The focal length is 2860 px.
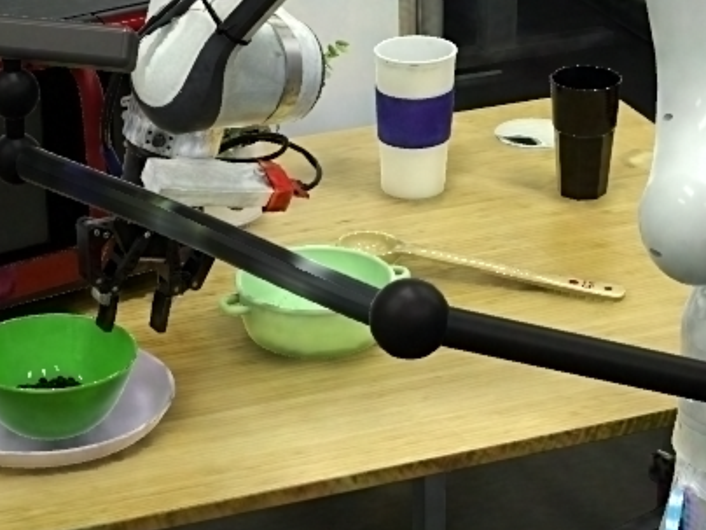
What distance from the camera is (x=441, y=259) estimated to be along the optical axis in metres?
2.882

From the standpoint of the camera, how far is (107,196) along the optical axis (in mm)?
1951

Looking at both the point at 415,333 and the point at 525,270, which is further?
the point at 525,270

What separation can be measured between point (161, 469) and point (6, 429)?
0.529ft

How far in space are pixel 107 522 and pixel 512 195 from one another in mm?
812

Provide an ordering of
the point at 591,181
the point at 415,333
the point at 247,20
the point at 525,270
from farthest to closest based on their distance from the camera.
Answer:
the point at 591,181, the point at 525,270, the point at 247,20, the point at 415,333

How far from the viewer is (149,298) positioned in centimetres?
284.9

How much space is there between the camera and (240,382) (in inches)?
105.48

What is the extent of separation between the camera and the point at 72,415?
8.287 feet

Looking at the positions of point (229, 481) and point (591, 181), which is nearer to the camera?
point (229, 481)

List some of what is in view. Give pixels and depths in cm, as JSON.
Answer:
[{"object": "bright green bowl", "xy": [109, 364], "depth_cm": 262.2}, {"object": "white cup", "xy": [429, 107], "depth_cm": 302.5}, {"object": "beige spoon", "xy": [390, 245], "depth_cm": 292.5}, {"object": "dark cup", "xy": [581, 174], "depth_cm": 305.9}]

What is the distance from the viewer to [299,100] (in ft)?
8.028

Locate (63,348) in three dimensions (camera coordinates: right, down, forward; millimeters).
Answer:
(-267, 78, 2642)

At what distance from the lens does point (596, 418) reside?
2.612m

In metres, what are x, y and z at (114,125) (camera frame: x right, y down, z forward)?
(-0.231, -0.135, 2.763)

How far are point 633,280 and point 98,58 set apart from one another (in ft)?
3.387

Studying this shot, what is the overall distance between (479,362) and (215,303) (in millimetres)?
289

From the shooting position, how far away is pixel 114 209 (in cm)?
194.9
